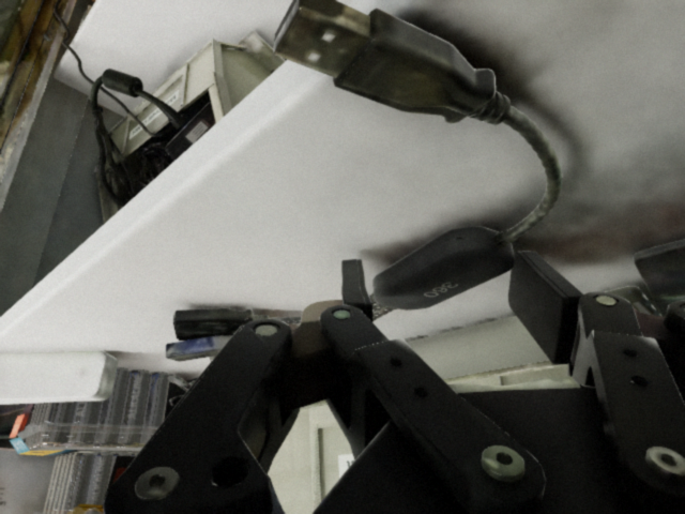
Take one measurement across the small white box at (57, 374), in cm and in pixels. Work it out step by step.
Real size ≈ 2.9 cm
Endpoints: (57, 352), (59, 402)
Apparent size = sqrt((59 - 57)^2 + (402 - 352)^2) = 50 px
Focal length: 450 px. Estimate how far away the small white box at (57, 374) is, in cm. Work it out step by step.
Depth = focal length * real size / apparent size = 450 * 2.9 / 50 = 26.1 cm
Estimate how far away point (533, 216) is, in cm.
12.7
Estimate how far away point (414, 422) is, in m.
0.074
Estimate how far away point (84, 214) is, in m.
0.460
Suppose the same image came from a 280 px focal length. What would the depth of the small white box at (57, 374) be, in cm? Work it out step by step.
Depth = focal length * real size / apparent size = 280 * 2.9 / 50 = 16.2 cm
